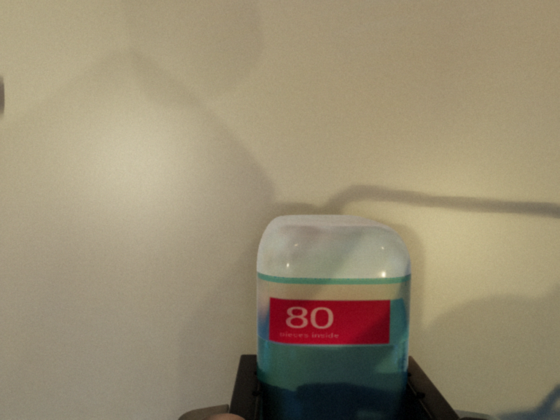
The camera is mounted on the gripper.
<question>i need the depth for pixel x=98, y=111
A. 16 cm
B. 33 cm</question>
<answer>A</answer>
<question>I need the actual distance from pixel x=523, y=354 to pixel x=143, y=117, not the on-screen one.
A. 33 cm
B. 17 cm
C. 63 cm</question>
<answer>B</answer>
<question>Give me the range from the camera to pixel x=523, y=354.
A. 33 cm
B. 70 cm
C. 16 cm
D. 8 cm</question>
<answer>C</answer>
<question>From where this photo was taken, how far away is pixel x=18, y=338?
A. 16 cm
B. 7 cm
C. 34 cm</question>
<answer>A</answer>
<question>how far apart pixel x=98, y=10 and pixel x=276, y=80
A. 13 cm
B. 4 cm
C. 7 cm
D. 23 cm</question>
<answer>C</answer>
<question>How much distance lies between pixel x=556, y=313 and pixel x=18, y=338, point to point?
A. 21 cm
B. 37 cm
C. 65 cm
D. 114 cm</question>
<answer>A</answer>
